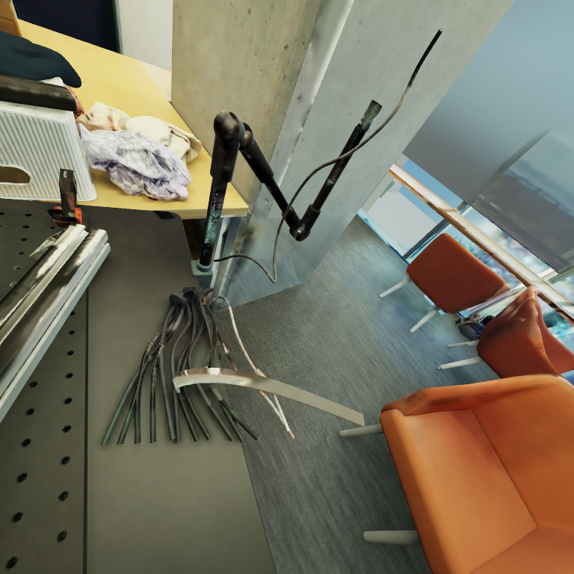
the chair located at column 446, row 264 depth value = 149.7 cm
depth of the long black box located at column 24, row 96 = 36.8 cm
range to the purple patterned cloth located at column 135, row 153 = 53.2 cm
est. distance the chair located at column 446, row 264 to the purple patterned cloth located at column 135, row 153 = 176.0 cm
